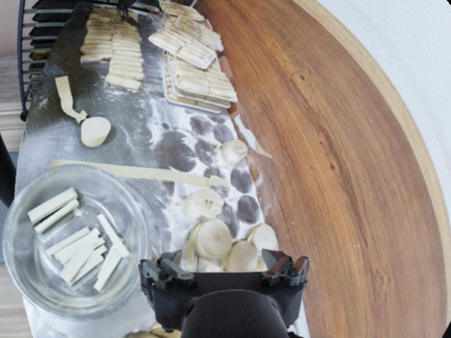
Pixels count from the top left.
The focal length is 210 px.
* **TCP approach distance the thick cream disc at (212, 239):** 8 in
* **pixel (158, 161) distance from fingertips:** 12 in
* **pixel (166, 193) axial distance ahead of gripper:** 9 in
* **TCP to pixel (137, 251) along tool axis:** 4 in
